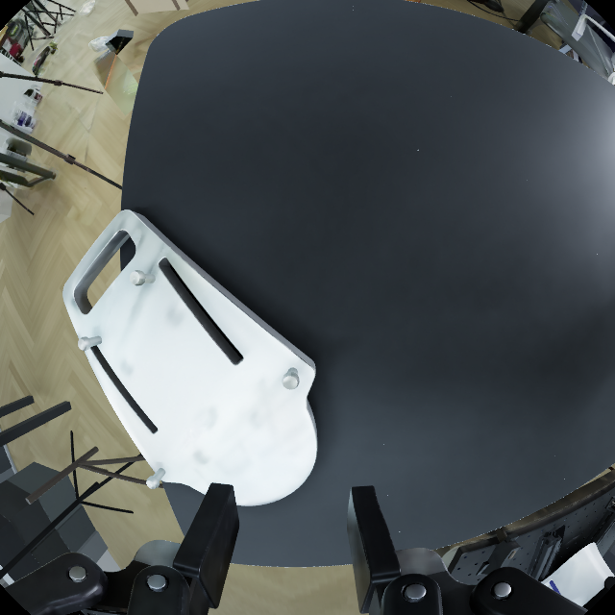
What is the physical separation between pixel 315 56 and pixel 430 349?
0.297 meters

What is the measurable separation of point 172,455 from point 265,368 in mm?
124

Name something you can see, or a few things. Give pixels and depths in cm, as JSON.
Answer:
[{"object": "white slab", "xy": [222, 422], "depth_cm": 20.6}]

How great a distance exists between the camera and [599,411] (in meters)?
0.219

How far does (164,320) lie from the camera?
20.2 cm

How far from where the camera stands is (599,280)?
209 mm

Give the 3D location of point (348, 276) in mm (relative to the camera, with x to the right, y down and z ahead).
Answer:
(31, -24, 217)

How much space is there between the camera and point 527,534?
236 mm

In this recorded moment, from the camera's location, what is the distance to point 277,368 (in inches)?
7.94

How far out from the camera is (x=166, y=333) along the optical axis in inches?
7.97

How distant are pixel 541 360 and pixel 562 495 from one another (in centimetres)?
25.6

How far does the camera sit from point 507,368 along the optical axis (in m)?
0.218

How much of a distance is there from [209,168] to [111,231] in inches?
3.97

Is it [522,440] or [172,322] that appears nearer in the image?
[172,322]

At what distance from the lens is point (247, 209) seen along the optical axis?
8.49 inches

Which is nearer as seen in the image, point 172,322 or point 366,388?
point 172,322

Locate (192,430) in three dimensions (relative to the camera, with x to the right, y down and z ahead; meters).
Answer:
(-0.095, 0.102, 0.207)
